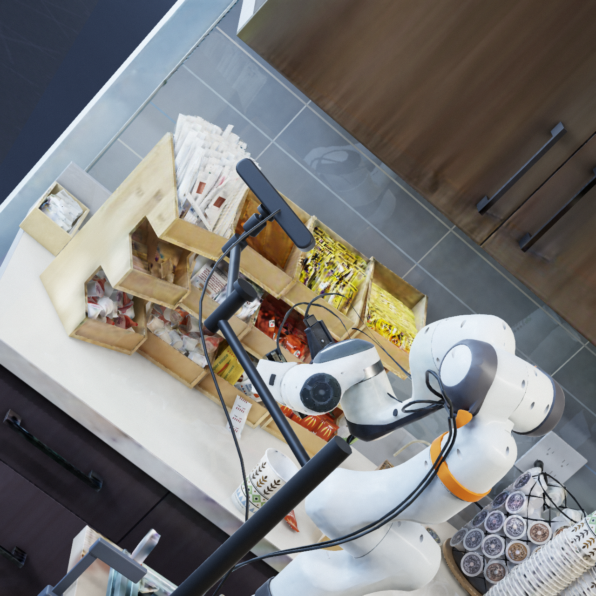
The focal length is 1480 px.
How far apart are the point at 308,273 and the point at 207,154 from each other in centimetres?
36.6

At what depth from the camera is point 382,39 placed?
2575 millimetres

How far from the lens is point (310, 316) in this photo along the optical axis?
2716mm

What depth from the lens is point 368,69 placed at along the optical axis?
259.7 cm

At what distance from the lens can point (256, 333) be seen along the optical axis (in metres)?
2.870

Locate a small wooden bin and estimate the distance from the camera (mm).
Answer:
(37, 225), 2880 mm

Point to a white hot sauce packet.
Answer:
(243, 409)

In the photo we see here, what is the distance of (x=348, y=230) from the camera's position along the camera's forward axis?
308.4cm

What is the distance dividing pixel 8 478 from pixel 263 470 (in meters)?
0.457

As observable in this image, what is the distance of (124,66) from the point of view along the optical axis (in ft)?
9.833

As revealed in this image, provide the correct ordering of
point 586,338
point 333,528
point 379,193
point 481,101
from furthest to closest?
1. point 379,193
2. point 586,338
3. point 481,101
4. point 333,528

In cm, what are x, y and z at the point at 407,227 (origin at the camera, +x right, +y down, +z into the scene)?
(22.7, -14.7, 307.9)

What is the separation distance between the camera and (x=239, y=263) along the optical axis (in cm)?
222.3

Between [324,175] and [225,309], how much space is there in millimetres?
997

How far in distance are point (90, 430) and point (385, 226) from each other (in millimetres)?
828

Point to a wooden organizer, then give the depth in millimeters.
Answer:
[100, 275], 2820 millimeters

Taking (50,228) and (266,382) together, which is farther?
(50,228)

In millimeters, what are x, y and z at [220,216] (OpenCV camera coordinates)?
(-140, -149, 2695)

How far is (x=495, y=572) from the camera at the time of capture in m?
3.113

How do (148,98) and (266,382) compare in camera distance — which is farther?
(148,98)
